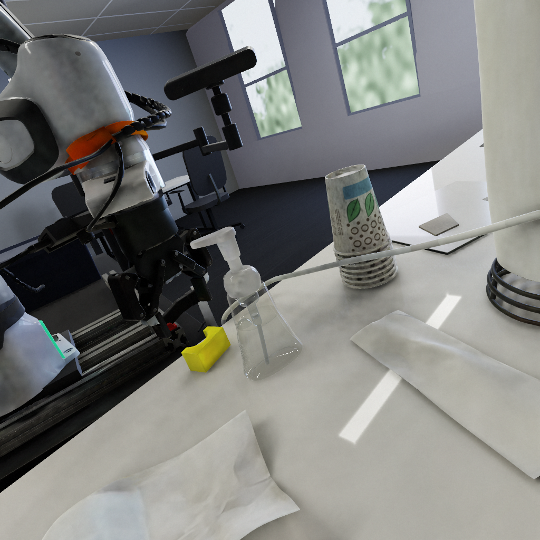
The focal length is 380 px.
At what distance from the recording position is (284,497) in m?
0.292

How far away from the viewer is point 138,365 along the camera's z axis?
63.8cm

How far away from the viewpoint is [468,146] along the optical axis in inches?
45.87

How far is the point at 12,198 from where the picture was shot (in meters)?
0.300

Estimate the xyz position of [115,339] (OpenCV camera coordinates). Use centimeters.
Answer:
(-28.5, 12.8, 69.9)

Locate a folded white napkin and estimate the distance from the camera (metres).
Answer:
(499, 409), 0.311 metres

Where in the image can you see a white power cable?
(432,244)

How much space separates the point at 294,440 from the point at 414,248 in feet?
0.842

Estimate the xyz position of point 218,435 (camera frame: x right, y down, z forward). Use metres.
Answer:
(-0.052, 0.165, 0.377)

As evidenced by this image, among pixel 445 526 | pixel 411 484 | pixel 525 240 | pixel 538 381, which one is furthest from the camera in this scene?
pixel 525 240

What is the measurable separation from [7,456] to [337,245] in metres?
0.565

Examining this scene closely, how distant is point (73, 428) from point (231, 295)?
1.115ft

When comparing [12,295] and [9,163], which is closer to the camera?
[9,163]

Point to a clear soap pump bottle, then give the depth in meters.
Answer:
(253, 319), 0.427 meters

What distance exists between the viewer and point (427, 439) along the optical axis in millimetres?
318

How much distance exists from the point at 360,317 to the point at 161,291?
0.858 feet

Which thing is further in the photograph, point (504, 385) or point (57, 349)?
point (57, 349)

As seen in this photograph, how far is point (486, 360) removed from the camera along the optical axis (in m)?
0.367

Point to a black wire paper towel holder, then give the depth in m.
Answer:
(497, 271), 0.476 m

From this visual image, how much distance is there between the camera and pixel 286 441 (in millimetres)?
362

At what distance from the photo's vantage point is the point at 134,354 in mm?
621
